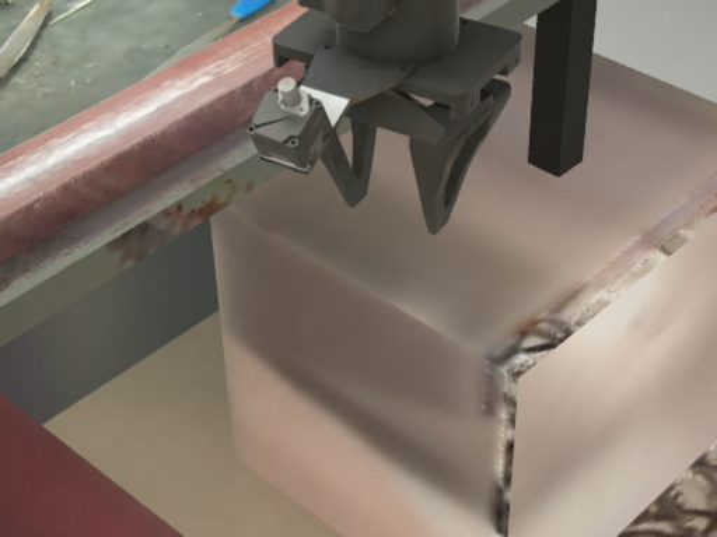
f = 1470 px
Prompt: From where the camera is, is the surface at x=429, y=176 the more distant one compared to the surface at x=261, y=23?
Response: No.

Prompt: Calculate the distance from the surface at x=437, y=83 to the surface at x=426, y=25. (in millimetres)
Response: 26

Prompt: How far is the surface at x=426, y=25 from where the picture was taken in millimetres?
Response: 652

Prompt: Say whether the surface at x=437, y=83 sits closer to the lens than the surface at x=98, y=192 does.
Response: Yes.

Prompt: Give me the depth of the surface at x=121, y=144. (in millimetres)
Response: 852

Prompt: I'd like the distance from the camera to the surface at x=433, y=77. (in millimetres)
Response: 655

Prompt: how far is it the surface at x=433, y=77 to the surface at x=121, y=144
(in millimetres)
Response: 261

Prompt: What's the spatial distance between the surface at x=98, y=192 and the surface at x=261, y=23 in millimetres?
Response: 185

